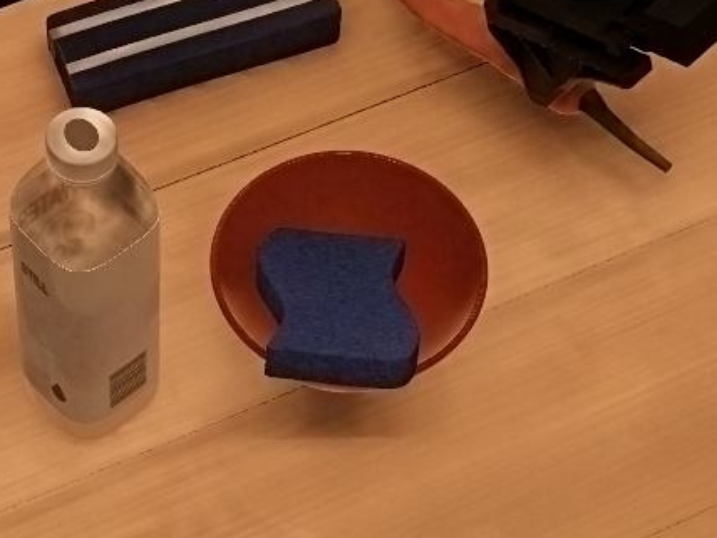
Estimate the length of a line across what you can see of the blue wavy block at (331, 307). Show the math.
Actual size ≈ 8.0 cm
Opposite edges: (263, 301), (413, 316)
Size in pixels = √((413 − 263)² + (316 − 301)²) = 151 px
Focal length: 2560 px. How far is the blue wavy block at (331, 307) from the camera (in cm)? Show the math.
Distance = focal length × actual size / size in pixels = 2560 × 8.0 / 151 = 135.6 cm
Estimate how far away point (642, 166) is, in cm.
144.1
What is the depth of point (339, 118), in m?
1.44
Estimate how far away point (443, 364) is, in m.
1.36
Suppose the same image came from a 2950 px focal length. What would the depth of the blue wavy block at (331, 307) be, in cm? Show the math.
Distance = focal length × actual size / size in pixels = 2950 × 8.0 / 151 = 156.3 cm
